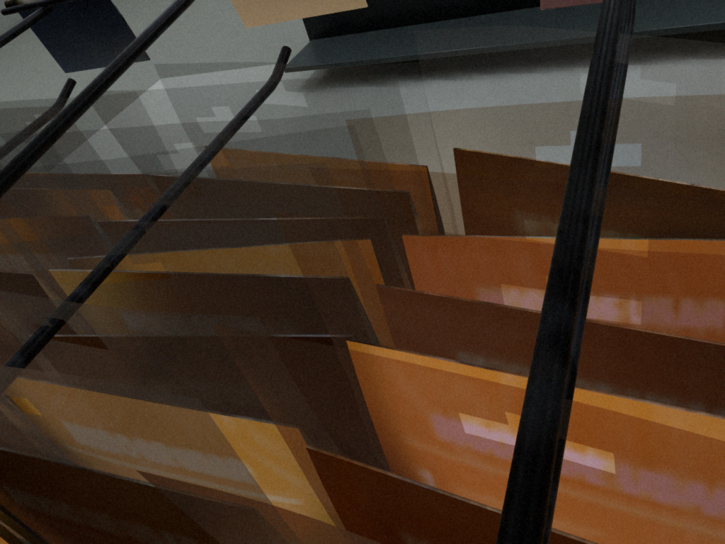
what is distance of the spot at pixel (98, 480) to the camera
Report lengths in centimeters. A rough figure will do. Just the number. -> 21
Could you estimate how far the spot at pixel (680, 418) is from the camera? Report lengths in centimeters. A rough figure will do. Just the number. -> 16
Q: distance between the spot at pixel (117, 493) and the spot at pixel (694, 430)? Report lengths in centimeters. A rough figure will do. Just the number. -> 18
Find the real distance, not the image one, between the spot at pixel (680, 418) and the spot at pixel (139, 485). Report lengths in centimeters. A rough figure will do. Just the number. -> 16
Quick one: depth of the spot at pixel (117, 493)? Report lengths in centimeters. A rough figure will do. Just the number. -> 20
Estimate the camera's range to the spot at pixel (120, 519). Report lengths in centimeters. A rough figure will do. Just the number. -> 22
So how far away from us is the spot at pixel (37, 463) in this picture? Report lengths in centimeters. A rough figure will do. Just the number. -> 22
